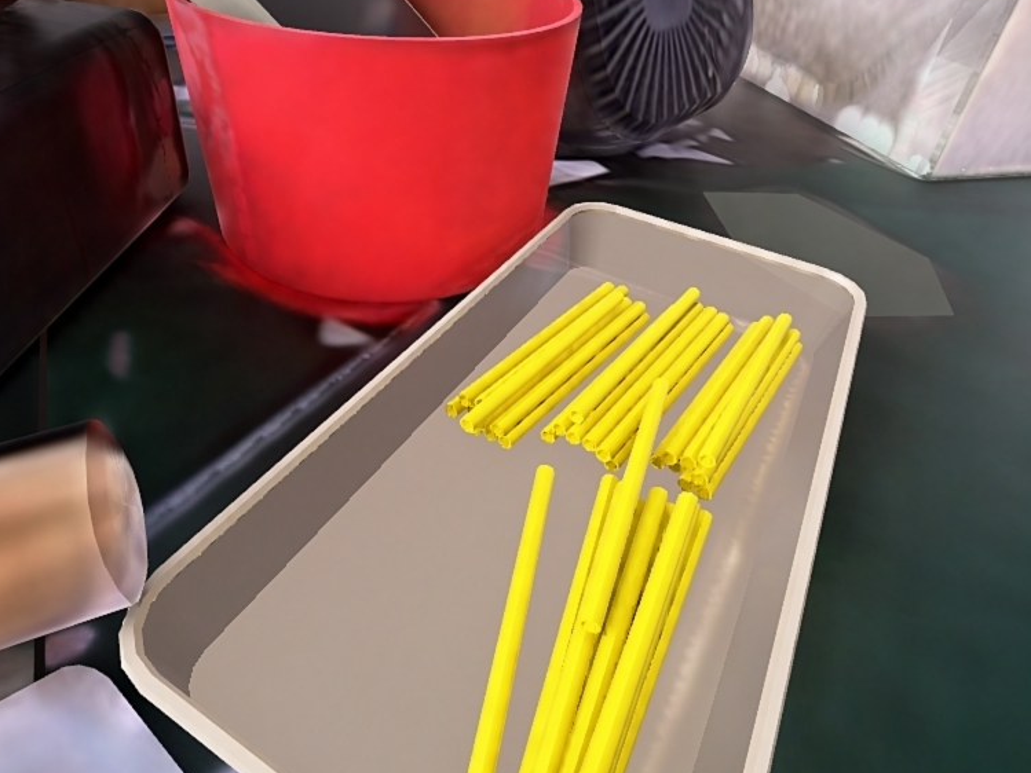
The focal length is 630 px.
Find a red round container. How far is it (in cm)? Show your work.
Position in the image: (322, 187)
Endpoints: (202, 149), (564, 107)
Size in the image = √((564 - 202)² + (149 - 107)²) = 364 px
Physical size ≈ 8.9 cm
Depth = focal length · physical size / size in the image = 630 · 8.9 / 364 = 15.4 cm
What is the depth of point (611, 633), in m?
0.092
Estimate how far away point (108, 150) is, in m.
0.152
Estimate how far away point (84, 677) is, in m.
0.085
